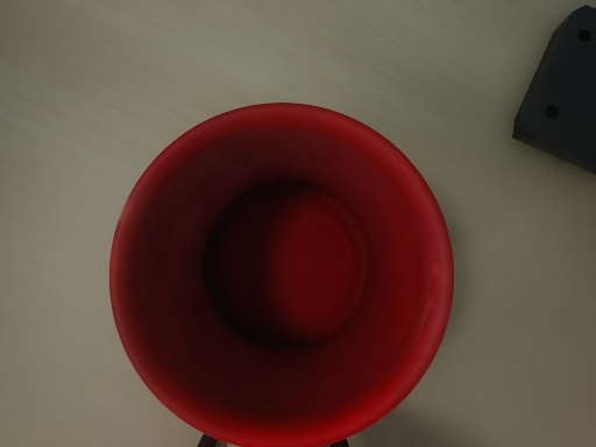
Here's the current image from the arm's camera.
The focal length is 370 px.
(1) How far into the scene is the red mug @ (275, 268), counting from the camera? Answer in a sentence.
Solution: Looking through the camera, the red mug @ (275, 268) is about 16.9 cm away.
(2) For a student exercise: find the displacement, in the gripper frame, from the fingertips to the surface at (84, 427). Answer in a sentence.
Solution: Seen from the gripper's frame, the fingertips reach the surface at (84, 427) by moving 8.7 cm to the left, 2.8 cm down and 2.0 cm forward.
(3) Depth reading at the surface at (4, 373)? Answer in a sentence.
Solution: From where the picture was taken, the surface at (4, 373) is about 16.7 cm away.
(4) Are my finger tips less than 3.6 cm off from the surface at (319, 247)?
Solution: nope
